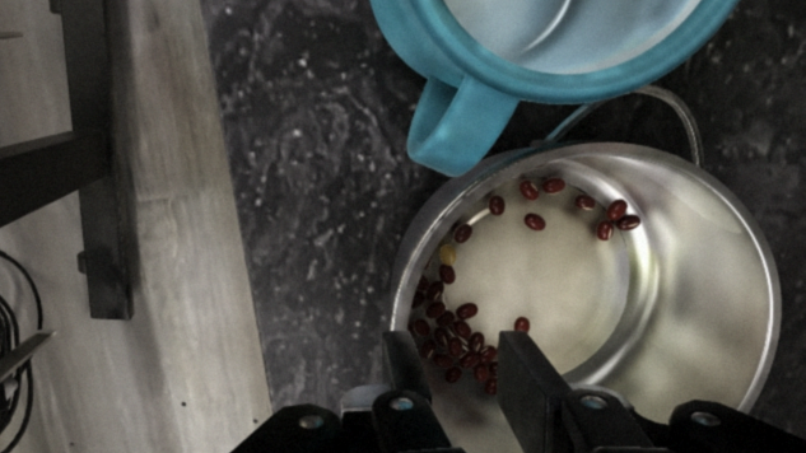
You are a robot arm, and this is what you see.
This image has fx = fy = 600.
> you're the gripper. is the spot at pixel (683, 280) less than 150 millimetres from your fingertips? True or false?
true
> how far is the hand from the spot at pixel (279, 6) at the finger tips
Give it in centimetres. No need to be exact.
The gap is 14 centimetres.
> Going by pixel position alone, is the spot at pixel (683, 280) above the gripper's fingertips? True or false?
True.
